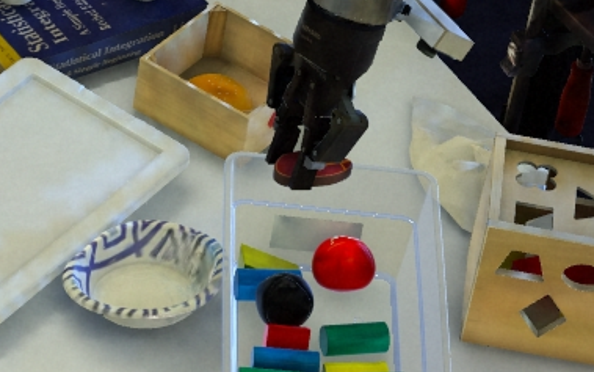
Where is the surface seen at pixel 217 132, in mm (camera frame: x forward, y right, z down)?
(3283, -78, -52)

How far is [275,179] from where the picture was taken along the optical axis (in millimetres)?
3039

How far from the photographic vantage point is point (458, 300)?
318.7cm

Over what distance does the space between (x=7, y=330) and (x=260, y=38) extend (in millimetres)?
472

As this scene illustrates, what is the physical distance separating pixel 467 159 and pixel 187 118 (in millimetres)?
276

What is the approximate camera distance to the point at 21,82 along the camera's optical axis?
10.722 ft

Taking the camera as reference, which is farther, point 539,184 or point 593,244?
point 539,184

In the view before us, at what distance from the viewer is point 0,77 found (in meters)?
3.267

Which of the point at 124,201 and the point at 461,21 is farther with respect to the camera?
the point at 461,21

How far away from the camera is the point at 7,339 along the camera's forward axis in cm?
305.4

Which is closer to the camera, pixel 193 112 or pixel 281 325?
pixel 281 325

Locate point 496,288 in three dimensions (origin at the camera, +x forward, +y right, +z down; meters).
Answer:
(3.097, 0.182, 0.093)

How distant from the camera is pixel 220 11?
337.6 centimetres

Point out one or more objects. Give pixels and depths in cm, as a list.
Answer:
- green cylinder (344, 346): 308.0 cm

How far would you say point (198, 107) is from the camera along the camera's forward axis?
3.282 m

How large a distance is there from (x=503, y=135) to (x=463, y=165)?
80 mm

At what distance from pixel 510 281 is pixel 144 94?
0.448 metres

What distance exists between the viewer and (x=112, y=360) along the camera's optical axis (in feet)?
10.019
